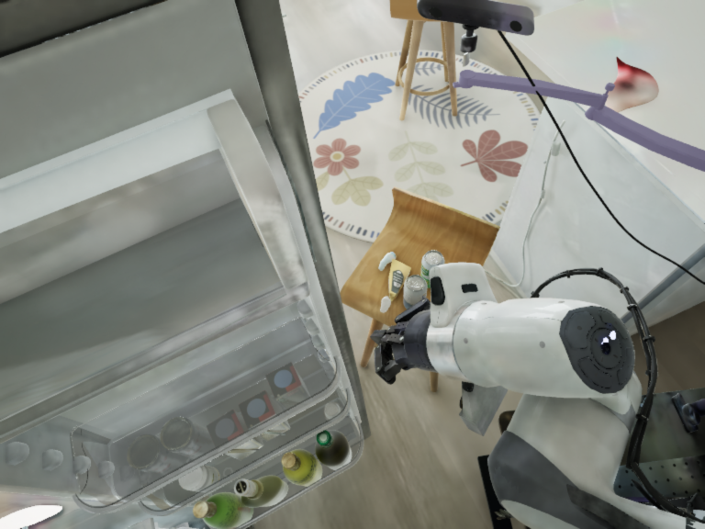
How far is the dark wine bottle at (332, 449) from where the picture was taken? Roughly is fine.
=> Roughly 90 centimetres.
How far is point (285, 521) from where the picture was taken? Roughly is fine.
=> Roughly 159 centimetres.
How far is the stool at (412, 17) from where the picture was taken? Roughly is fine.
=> Roughly 204 centimetres.
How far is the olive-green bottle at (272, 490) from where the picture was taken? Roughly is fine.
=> Roughly 93 centimetres.
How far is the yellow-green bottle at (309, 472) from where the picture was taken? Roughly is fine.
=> Roughly 92 centimetres.
